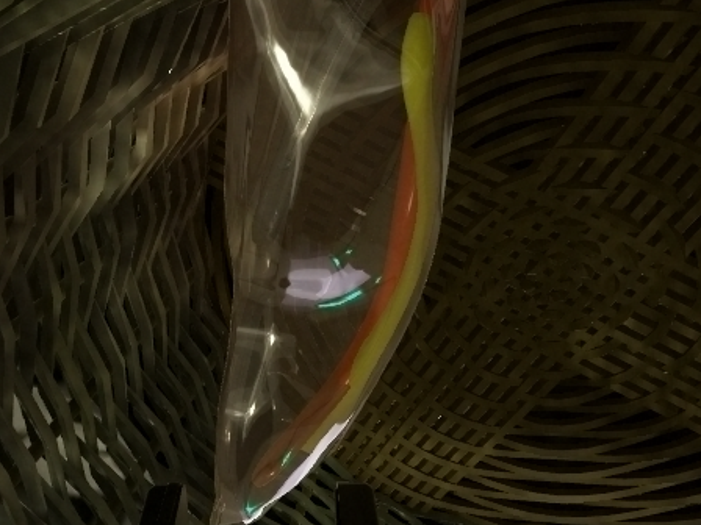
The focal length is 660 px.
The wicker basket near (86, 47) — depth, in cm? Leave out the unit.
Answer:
7.4
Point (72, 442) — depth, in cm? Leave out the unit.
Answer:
13.0
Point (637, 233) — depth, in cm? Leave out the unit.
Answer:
14.4
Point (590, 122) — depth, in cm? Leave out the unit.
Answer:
13.5
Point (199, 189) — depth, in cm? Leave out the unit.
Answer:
15.5
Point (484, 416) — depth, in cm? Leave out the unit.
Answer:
18.1
